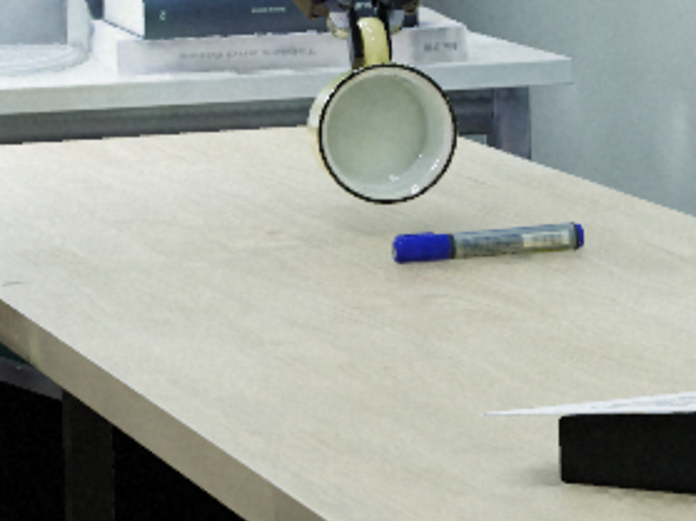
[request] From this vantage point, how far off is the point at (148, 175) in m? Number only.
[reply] 3.90
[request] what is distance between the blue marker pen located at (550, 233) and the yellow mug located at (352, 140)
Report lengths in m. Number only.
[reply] 0.26
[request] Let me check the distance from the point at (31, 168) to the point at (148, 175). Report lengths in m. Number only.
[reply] 0.13
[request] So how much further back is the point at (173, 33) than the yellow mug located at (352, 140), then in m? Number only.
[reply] 0.76
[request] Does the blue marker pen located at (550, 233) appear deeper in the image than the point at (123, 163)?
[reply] No.
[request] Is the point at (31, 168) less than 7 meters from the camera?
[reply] Yes.
